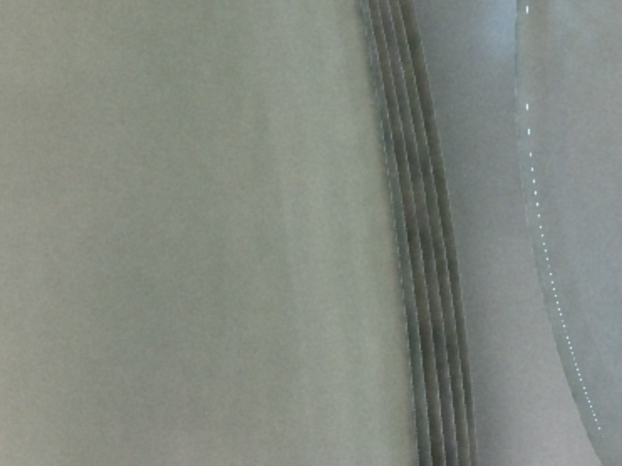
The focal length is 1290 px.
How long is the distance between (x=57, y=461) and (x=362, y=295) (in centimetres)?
5.1

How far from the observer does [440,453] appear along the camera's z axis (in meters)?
0.158

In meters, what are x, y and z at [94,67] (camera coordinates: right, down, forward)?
(-0.028, -0.022, 0.171)

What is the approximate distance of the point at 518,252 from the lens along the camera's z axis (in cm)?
20.1

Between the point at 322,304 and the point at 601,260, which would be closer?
the point at 601,260

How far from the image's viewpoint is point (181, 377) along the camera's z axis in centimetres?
16.6

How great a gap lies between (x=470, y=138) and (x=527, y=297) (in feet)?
0.088

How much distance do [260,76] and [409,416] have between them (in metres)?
0.046

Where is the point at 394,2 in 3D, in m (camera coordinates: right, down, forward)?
(0.011, -0.031, 0.176)

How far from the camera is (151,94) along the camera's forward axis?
168 mm

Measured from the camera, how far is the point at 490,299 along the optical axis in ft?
0.664

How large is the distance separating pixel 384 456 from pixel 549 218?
36 mm

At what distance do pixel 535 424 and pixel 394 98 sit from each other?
2.57 inches

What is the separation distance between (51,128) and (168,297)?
0.091 ft

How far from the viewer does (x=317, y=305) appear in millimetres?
156

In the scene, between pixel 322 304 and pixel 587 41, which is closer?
pixel 587 41

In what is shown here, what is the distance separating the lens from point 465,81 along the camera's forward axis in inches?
8.06

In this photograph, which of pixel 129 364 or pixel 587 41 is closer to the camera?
pixel 587 41

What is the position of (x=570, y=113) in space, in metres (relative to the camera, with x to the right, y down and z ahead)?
(0.026, -0.012, 0.131)

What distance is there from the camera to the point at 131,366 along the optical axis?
16.8cm

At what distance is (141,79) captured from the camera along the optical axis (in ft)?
0.553
